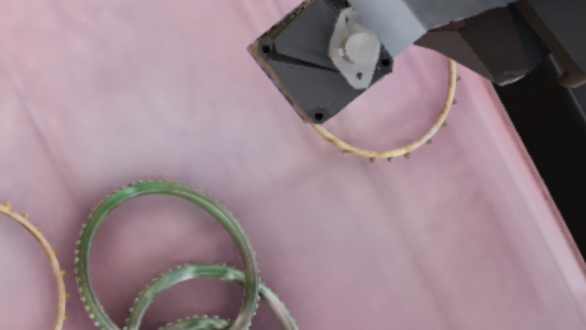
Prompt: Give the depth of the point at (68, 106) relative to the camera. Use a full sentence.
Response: From where the picture was taken, the point at (68, 106) is about 99.7 centimeters away.

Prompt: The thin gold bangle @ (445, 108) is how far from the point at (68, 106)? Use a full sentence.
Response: A straight line from the point at (68, 106) to the thin gold bangle @ (445, 108) would be 11.7 centimeters long.

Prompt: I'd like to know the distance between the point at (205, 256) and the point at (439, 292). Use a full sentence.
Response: The 3D distance between the point at (205, 256) and the point at (439, 292) comes to 7.5 centimeters.

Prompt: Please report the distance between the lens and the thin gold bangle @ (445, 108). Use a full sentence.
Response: The z-distance from the camera to the thin gold bangle @ (445, 108) is 104.1 centimeters.

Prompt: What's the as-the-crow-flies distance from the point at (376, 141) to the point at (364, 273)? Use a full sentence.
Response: The point at (376, 141) and the point at (364, 273) sit about 3.9 centimeters from each other.

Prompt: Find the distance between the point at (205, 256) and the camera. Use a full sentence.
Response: The point at (205, 256) appears at a camera distance of 100.6 centimeters.

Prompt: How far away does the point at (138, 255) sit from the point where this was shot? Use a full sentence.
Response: As far as I can tell, the point at (138, 255) is 99.8 centimeters from the camera.

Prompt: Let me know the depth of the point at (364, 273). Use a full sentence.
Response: Relative to the camera, the point at (364, 273) sits at a depth of 102.6 centimeters.

